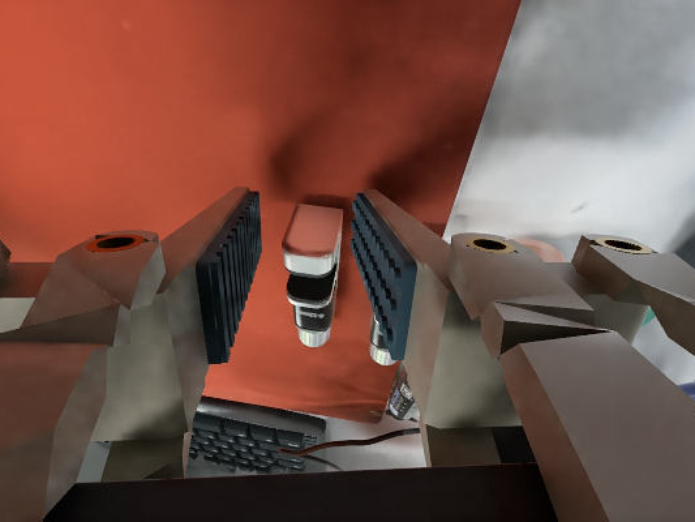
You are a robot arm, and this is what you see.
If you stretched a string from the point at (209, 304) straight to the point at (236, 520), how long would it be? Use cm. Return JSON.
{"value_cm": 3.8}
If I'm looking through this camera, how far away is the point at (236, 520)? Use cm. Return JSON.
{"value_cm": 1.7}
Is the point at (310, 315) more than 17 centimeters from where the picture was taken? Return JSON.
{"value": false}
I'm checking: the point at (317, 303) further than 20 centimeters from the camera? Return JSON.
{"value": false}
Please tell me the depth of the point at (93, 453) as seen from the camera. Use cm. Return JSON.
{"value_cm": 49.5}
